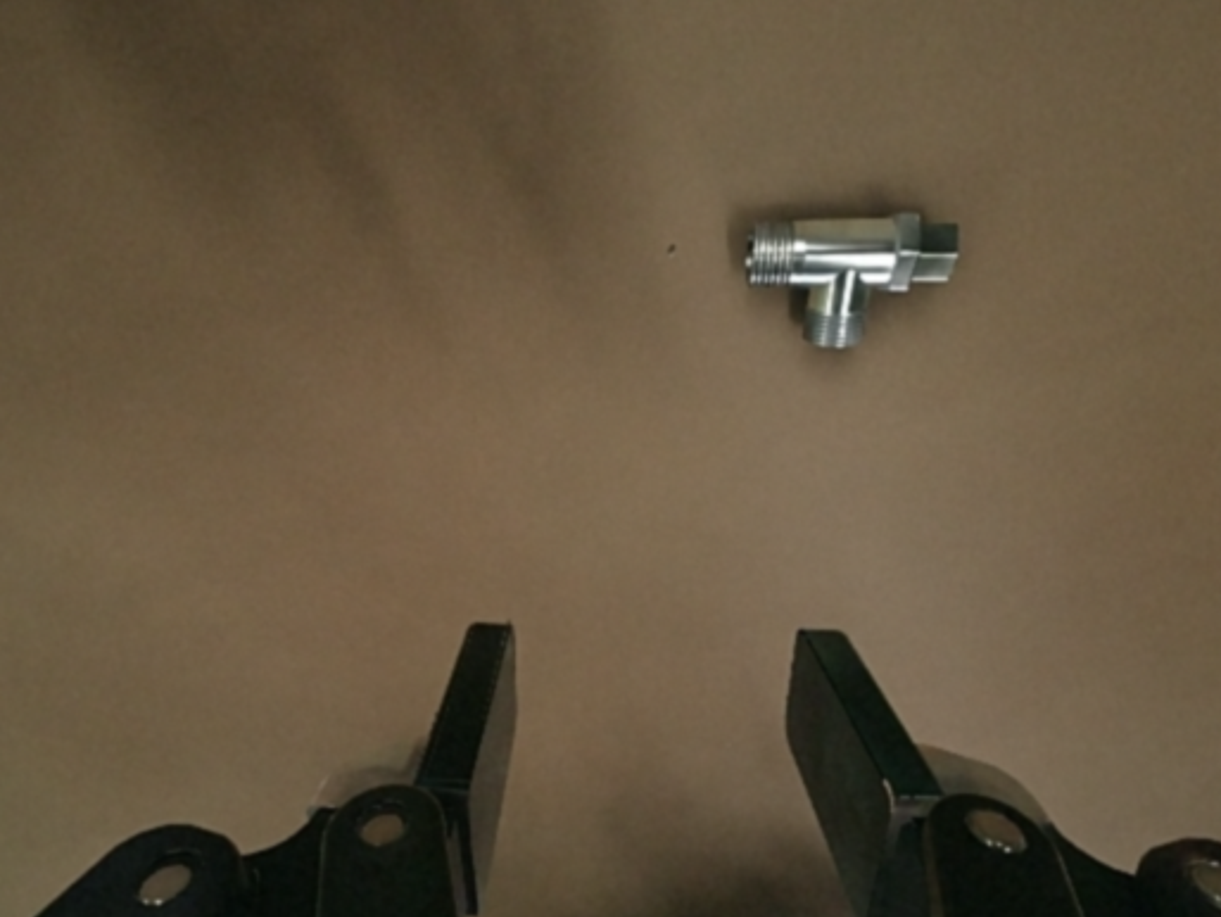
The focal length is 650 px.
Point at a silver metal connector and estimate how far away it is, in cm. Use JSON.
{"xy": [844, 272], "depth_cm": 19.2}
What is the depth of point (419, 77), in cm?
19.3
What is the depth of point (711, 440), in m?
0.24
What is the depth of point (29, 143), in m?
0.21
